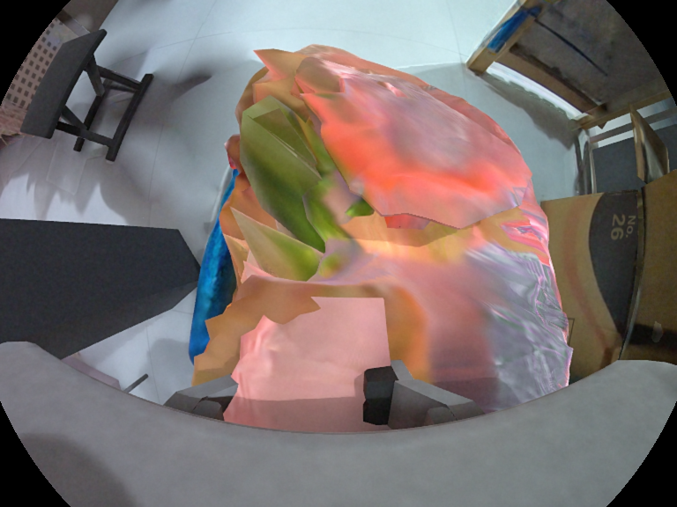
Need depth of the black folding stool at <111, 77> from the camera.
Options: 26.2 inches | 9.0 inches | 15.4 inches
15.4 inches
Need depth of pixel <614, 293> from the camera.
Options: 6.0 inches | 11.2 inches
11.2 inches
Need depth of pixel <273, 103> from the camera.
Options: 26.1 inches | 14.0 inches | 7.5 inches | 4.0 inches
4.0 inches
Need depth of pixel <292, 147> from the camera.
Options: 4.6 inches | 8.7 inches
4.6 inches
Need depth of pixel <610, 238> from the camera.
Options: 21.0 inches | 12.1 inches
12.1 inches
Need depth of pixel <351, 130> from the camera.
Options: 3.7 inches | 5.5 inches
3.7 inches
